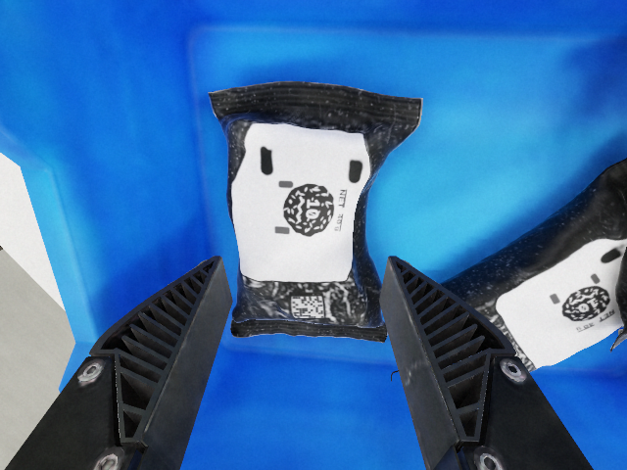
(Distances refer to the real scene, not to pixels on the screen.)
From the spot at (209,249), how far is the spot at (603,134)? -> 21.1 cm.
From the spot at (572,284), how far is the spot at (171,201)? -> 19.0 cm.
From the spot at (159,97), how far is the spot at (519,273)? -> 17.9 cm.
The spot at (603,134) — depth? -> 12.9 cm.
Taking the spot at (158,450) as the reference, how far behind it is the spot at (171,201) in depth? -> 6.6 cm.
The spot at (572,284) is how far from the camera? -> 12.4 cm.
Could you estimate how far the spot at (209,249) is from the camera? -> 15.9 cm.
